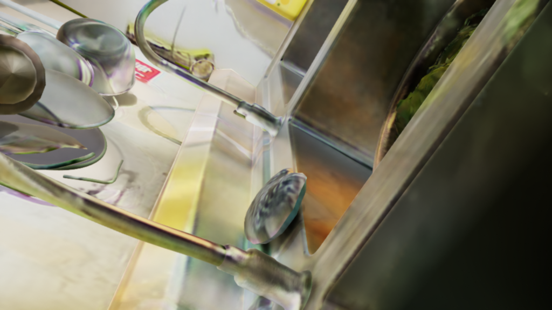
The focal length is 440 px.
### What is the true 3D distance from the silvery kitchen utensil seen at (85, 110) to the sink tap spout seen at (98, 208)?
25.0 cm

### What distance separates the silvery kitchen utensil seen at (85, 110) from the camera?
54.2 cm

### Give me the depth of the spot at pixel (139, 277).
43.8 cm

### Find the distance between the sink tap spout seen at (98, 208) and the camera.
33.3 cm

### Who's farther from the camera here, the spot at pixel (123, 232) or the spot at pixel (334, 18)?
the spot at pixel (334, 18)

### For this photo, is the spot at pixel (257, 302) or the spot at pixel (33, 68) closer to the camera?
the spot at pixel (33, 68)

